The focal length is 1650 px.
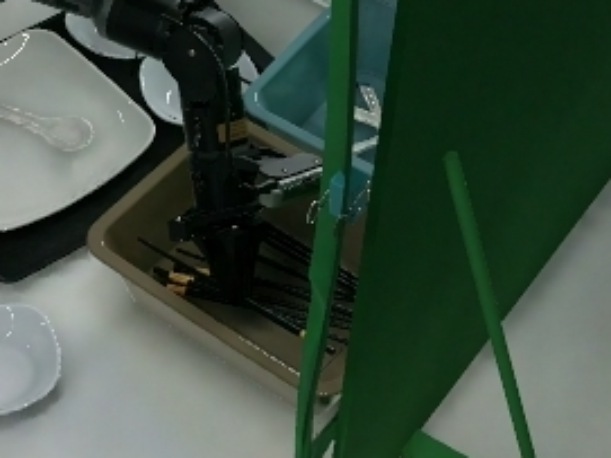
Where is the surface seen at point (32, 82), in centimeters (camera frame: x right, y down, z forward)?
(-29.9, -16.1, 181.5)

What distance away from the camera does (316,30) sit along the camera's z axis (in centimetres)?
175.9

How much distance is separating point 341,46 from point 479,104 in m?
0.235

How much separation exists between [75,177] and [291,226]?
235 mm

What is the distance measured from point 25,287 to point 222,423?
0.256 meters

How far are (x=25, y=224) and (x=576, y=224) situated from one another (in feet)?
1.849

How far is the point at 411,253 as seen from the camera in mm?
1270

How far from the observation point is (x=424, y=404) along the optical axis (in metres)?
1.518

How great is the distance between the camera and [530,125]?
4.576 feet

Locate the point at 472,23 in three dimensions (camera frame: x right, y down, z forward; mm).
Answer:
(115, -142, 1149)

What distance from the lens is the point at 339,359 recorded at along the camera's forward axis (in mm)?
1591

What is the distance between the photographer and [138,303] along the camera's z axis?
1.627m

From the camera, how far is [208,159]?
1.479 metres

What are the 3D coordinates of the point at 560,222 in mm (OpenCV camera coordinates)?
(254, -7, 1649)

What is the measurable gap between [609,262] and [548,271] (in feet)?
0.211

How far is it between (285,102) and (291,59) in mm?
46

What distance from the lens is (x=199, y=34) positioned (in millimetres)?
1448

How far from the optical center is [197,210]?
1501mm
